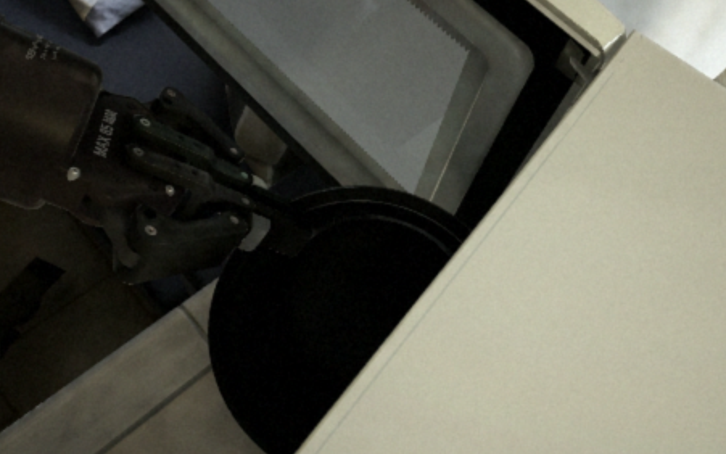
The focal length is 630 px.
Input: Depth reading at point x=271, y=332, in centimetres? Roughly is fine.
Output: approximately 42 centimeters
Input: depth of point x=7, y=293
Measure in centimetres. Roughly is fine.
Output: approximately 129 centimeters
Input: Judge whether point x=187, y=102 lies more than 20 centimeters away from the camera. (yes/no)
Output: yes
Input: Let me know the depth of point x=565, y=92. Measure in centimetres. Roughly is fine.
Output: approximately 27 centimeters
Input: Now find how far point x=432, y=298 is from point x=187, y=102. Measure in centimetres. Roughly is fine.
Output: approximately 23 centimeters
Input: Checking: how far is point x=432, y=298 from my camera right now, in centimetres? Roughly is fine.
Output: approximately 19 centimeters
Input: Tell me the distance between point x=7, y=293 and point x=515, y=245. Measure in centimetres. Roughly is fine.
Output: approximately 133 centimeters
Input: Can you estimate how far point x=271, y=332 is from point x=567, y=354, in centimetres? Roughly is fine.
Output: approximately 26 centimeters
